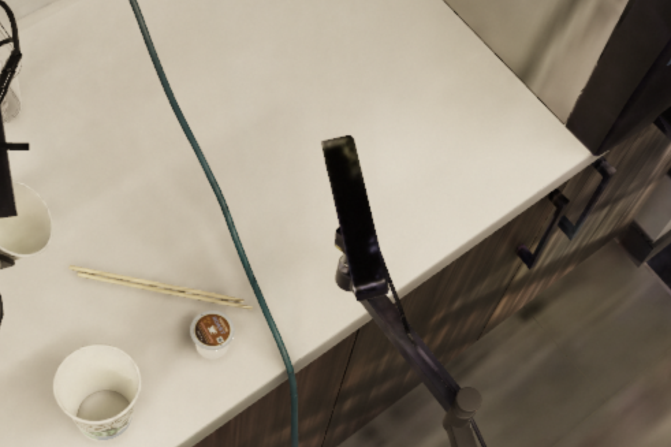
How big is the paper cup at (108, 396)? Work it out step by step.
Real span ≈ 10.2 cm
Opposite edges: (67, 355), (131, 419)
Span in pixels = √((131 - 67)² + (419 - 355)²) = 91 px
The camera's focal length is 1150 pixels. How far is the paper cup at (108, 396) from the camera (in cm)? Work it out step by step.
Depth = focal length × real span / span in pixels = 1150 × 10.2 / 91 = 128.9 cm
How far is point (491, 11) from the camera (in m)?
1.59
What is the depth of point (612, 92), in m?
1.49
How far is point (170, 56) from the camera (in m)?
1.53
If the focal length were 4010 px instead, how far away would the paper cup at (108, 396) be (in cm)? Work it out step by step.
Depth = focal length × real span / span in pixels = 4010 × 10.2 / 91 = 449.5 cm
